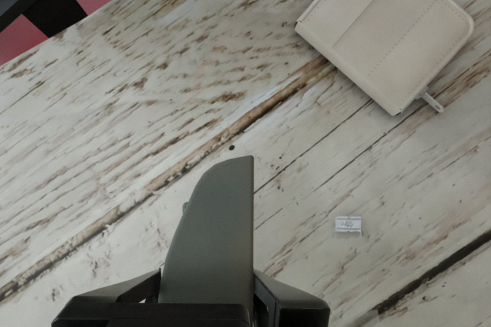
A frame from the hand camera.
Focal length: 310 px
the small white label depth along approach from fingertips	8 centimeters
the beige zip wallet depth along approach from fingertips	10 centimeters
the beige zip wallet up/down from approach axis (gripper frame)	16 centimeters up
pre-approach end effector alignment for the small white label	12 centimeters to the right / 1 centimeter up
the beige zip wallet lateral position vs fingertips	14 centimeters to the right
